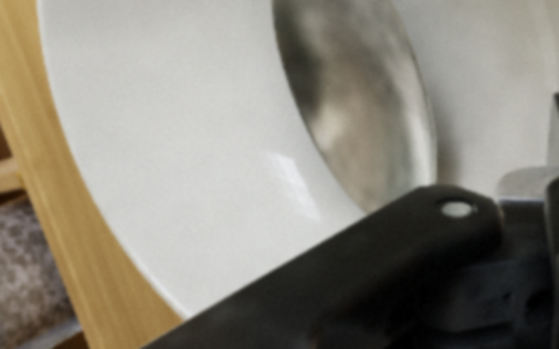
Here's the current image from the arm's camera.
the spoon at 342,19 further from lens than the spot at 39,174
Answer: No.
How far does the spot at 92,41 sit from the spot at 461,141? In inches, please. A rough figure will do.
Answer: 4 in.
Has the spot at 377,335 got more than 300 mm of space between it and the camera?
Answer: No.
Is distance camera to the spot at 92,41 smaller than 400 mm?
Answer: Yes.
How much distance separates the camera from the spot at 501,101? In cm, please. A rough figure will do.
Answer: 21 cm.
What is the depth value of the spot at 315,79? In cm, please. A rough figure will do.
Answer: 22 cm.
